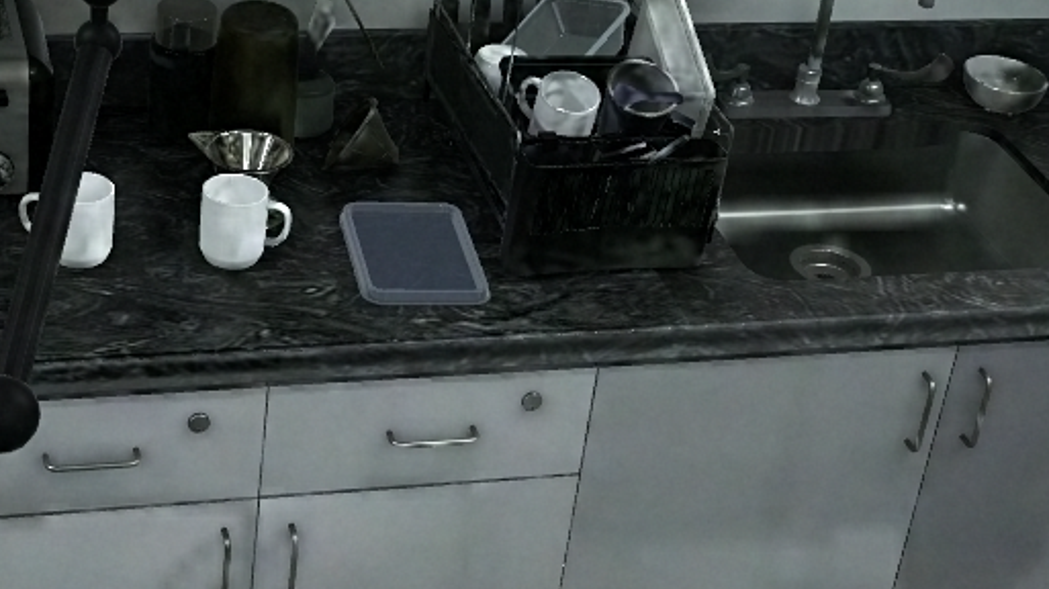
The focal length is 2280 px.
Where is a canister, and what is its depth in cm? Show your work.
Pixel: (260, 97)
Edge pixels: (212, 67), (298, 75)
Apparent span = √((298 − 212)² + (75 − 67)²) = 86 px
True span ≈ 10.6 cm
Depth = focal length × true span ÷ apparent span = 2280 × 10.6 ÷ 86 = 281.0 cm
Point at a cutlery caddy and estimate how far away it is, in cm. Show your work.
Pixel: (567, 203)
Edge pixels: (509, 204), (719, 193)
Apparent span = √((719 − 509)² + (204 − 193)²) = 210 px
True span ≈ 25.9 cm
Depth = focal length × true span ÷ apparent span = 2280 × 25.9 ÷ 210 = 281.2 cm
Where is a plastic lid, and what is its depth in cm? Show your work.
Pixel: (391, 270)
Edge pixels: (350, 253), (476, 253)
Apparent span = 476 − 350 = 126 px
True span ≈ 15.2 cm
Depth = focal length × true span ÷ apparent span = 2280 × 15.2 ÷ 126 = 275.0 cm
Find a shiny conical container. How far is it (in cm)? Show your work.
Pixel: (248, 142)
Edge pixels: (190, 138), (285, 164)
Apparent span = √((285 − 190)² + (164 − 138)²) = 98 px
True span ≈ 11.9 cm
Depth = focal length × true span ÷ apparent span = 2280 × 11.9 ÷ 98 = 276.9 cm
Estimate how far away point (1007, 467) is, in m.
2.96
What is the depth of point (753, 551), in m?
2.92
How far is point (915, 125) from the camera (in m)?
3.23
